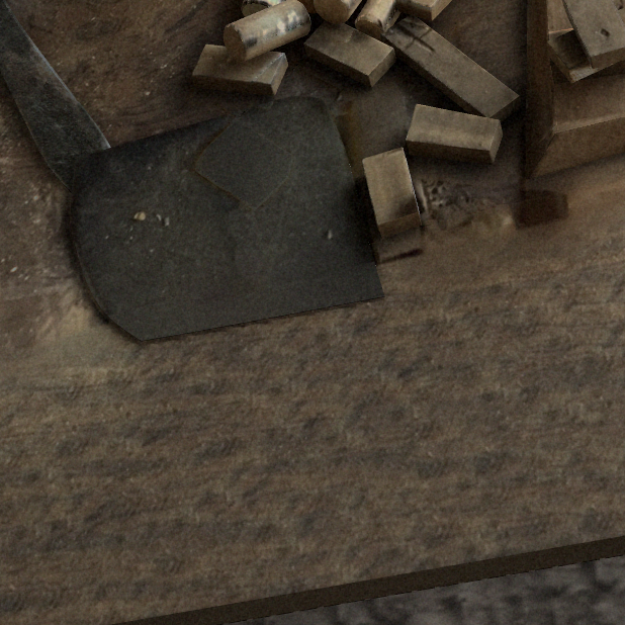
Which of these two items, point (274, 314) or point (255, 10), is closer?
point (274, 314)

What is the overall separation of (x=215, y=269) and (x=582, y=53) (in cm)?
22.2

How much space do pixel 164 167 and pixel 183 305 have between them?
0.308 feet

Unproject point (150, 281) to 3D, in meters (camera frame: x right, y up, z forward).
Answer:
(-0.086, 0.016, 1.360)

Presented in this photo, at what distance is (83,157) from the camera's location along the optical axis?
1.414m

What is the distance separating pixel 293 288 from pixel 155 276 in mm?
77

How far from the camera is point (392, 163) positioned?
135.8 cm

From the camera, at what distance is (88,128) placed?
1.426m

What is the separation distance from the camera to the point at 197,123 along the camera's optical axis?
1415 mm

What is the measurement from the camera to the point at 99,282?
1366 mm

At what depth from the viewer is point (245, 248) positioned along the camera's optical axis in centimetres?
136.1

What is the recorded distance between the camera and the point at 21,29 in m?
1.474

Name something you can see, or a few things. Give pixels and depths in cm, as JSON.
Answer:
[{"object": "block", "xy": [330, 37], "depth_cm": 141.8}, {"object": "dark grey sheet", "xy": [179, 243], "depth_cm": 137.2}, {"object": "long slat", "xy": [452, 64], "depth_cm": 139.1}]

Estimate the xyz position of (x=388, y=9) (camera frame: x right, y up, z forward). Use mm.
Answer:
(42, 166, 1414)

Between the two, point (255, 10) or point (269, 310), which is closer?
point (269, 310)

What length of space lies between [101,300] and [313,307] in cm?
11.5

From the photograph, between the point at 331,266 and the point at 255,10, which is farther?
the point at 255,10

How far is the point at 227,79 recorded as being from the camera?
141.6 centimetres
